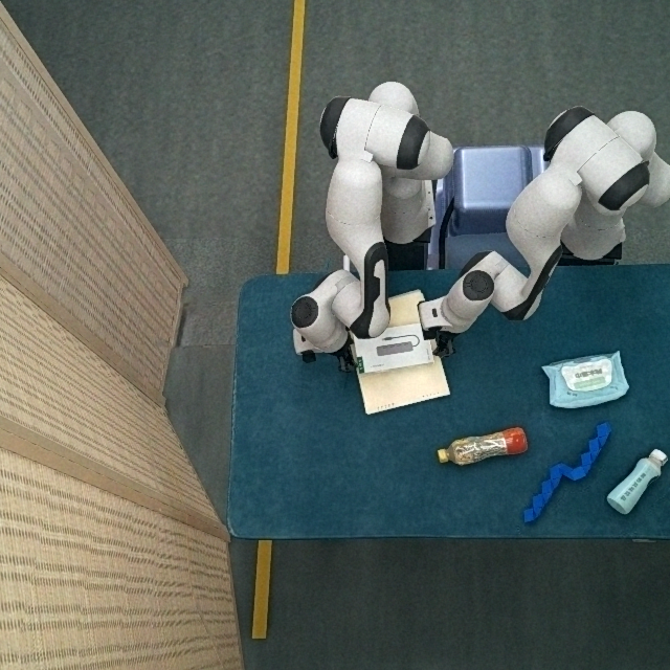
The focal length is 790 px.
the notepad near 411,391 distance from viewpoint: 2.00 meters.
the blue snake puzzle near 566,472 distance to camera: 1.88 meters.
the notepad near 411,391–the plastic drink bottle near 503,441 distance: 0.26 meters.
